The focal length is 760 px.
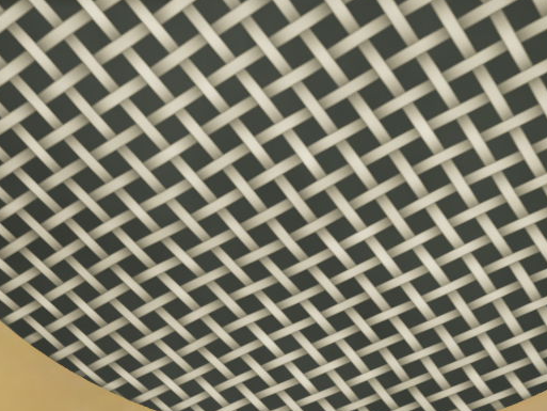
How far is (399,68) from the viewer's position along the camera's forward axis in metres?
0.080

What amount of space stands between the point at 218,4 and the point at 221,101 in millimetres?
11

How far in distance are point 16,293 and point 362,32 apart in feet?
0.190

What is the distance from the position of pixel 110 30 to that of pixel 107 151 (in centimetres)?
1.5

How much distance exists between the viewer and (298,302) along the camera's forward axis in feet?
0.328

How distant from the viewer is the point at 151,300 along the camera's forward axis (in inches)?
4.01

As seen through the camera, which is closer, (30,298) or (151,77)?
(151,77)

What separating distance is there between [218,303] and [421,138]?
0.035 m

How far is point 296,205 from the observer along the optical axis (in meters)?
0.091

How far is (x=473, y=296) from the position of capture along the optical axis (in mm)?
97

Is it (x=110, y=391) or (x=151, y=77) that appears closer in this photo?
(x=151, y=77)

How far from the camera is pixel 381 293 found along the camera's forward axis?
0.322ft

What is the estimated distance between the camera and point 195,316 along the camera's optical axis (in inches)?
4.05

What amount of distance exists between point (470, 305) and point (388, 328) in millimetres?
11

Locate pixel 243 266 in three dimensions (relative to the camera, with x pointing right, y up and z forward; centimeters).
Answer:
(-0.4, -0.8, 9.7)

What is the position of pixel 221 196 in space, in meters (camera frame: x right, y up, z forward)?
(-0.006, 0.001, 0.091)

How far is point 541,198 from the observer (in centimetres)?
8.8

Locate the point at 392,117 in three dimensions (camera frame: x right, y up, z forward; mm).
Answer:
(13, 10, 84)

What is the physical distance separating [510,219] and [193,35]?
0.042 meters

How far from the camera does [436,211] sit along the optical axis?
0.090 m

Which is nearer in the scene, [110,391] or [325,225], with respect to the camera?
[325,225]
